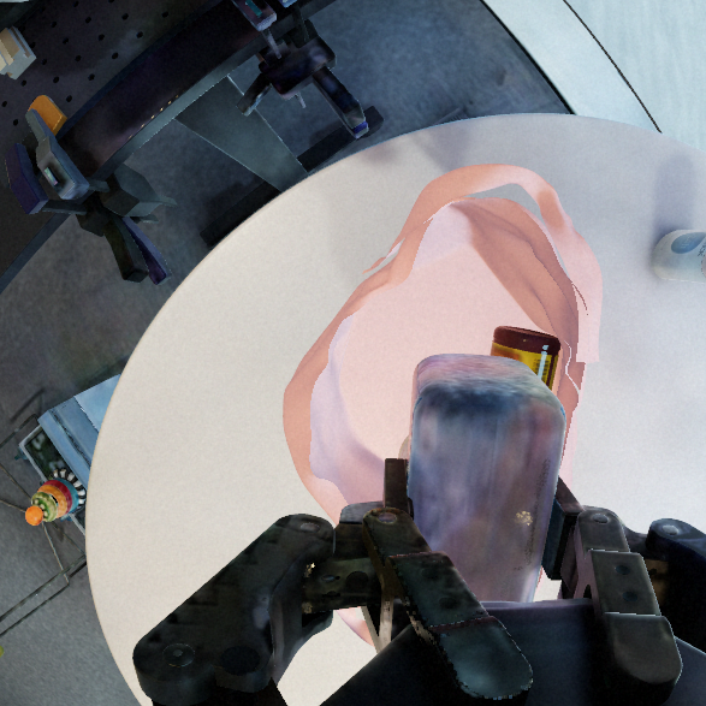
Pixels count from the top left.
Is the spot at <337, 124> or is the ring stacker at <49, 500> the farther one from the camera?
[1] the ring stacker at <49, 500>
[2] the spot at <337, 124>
[2]
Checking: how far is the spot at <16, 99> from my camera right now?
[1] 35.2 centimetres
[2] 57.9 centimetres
[1]
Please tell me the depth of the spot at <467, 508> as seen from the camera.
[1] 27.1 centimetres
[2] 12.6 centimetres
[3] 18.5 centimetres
[2]
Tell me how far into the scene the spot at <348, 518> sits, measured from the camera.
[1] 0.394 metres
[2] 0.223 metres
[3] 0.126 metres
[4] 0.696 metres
[3]
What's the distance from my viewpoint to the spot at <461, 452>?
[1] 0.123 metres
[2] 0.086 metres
[1]
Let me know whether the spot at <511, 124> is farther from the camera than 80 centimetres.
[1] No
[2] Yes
[1]
